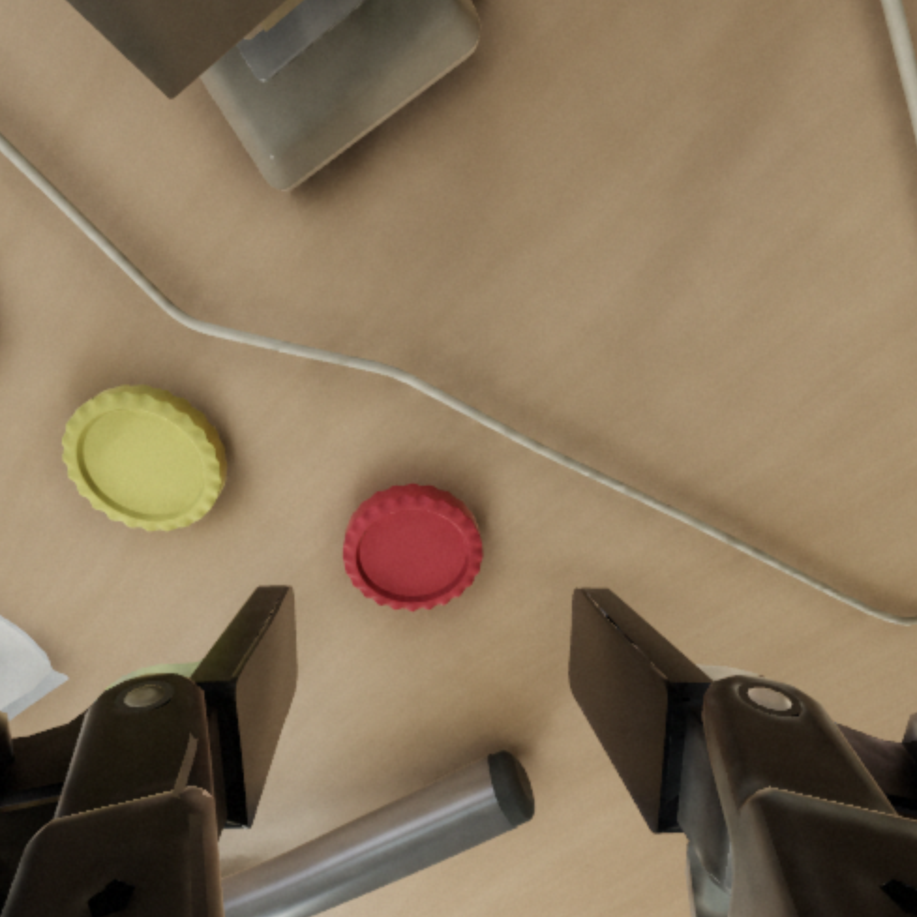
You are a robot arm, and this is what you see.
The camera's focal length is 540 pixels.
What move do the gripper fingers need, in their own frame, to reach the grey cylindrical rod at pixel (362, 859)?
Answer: left by 1.7 cm, down by 8.7 cm, forward by 3.2 cm
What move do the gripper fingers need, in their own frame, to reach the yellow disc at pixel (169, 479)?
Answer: left by 5.5 cm, up by 2.8 cm, forward by 1.0 cm
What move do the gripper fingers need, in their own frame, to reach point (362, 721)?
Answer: left by 1.7 cm, down by 5.0 cm, forward by 4.2 cm
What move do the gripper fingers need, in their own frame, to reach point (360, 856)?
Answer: left by 1.8 cm, down by 8.6 cm, forward by 3.2 cm
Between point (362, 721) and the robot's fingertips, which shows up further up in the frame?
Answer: the robot's fingertips
